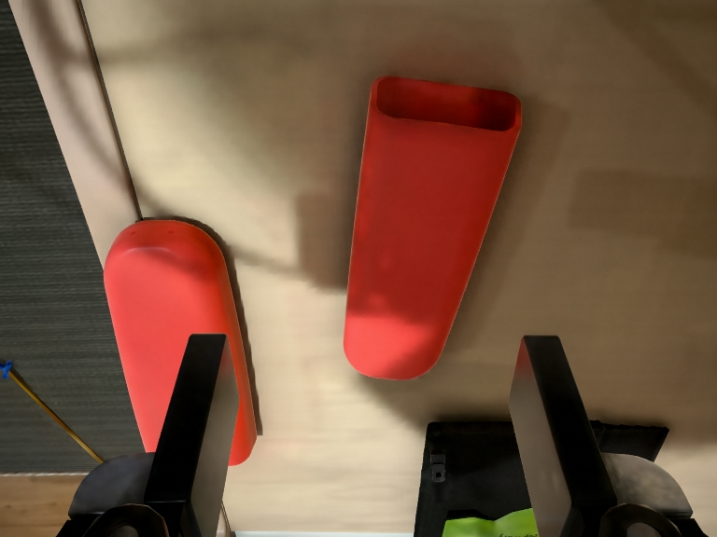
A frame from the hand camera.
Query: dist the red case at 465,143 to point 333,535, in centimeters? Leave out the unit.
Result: 24.8
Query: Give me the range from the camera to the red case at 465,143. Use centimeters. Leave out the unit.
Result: 17.0
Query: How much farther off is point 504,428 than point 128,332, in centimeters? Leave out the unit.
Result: 5.0
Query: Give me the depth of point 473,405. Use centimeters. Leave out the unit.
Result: 26.5
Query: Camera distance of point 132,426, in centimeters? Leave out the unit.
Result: 139.5
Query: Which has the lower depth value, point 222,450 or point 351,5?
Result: point 222,450
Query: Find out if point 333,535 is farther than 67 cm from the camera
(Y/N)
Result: N
